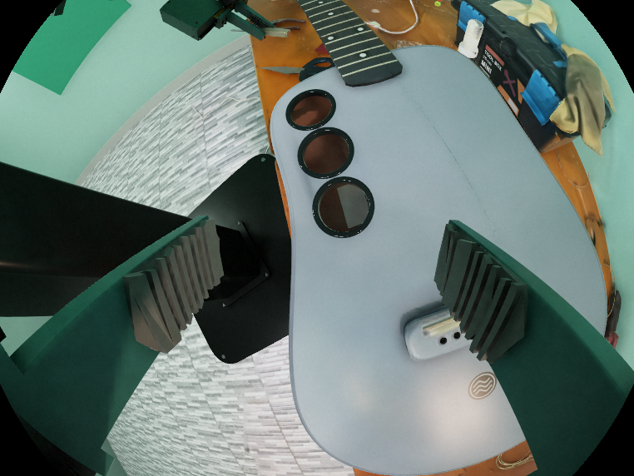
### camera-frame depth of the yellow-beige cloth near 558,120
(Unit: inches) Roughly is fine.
5 inches.

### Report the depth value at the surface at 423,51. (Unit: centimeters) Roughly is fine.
17 centimeters.

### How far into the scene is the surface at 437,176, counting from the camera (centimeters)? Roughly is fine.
16 centimeters.

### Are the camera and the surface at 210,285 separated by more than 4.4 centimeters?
Yes.

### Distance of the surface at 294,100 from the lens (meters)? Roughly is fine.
0.20 meters.

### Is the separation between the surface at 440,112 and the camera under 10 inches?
Yes.

